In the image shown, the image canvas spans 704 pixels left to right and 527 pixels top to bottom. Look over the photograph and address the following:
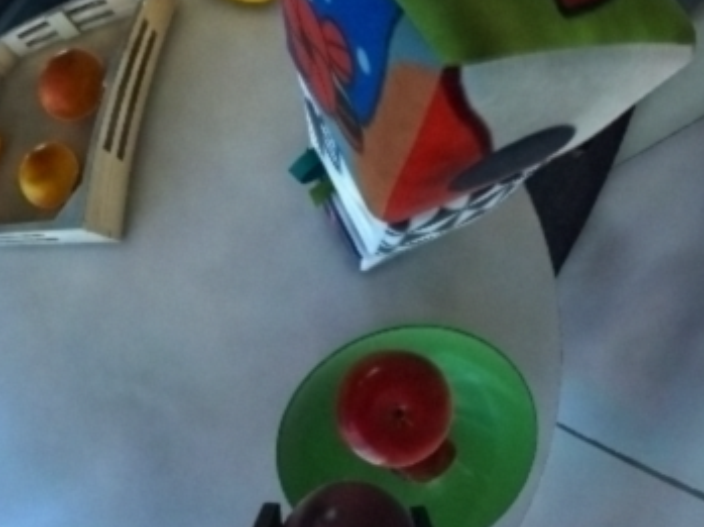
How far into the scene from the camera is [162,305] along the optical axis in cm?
26.5

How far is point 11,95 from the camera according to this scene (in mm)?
282

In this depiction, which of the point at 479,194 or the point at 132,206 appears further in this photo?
the point at 132,206

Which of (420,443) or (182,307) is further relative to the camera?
(182,307)

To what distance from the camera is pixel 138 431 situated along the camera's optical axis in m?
0.252

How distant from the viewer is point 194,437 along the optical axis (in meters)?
0.253

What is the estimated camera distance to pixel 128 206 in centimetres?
27.4

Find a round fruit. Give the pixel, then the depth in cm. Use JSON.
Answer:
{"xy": [57, 176], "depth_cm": 22.8}

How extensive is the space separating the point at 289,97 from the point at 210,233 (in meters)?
0.134

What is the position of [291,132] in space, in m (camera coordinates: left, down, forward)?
(0.050, -0.109, 0.283)

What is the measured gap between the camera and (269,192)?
0.909 ft

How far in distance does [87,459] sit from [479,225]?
42.3cm

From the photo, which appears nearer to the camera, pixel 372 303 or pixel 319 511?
pixel 319 511

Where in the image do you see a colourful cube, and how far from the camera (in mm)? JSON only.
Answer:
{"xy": [420, 79], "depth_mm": 40}

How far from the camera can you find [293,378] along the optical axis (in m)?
0.261

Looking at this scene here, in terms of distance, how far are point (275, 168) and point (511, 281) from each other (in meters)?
0.212

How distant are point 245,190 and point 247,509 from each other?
0.884ft

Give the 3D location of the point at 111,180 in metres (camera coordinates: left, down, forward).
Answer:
(0.201, -0.070, 0.250)

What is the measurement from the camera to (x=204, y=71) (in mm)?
290

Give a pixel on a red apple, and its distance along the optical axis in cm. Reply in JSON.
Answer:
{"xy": [402, 429], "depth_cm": 18.3}
